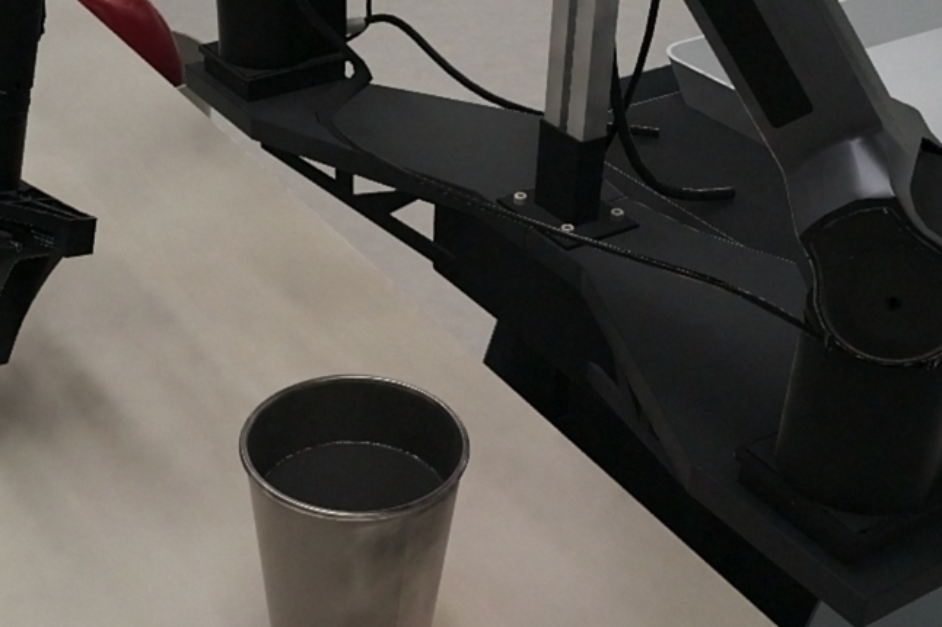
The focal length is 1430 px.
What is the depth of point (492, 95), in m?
1.10
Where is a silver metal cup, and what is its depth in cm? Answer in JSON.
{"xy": [375, 515], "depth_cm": 52.2}
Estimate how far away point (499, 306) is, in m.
0.97
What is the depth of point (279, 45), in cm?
106.2
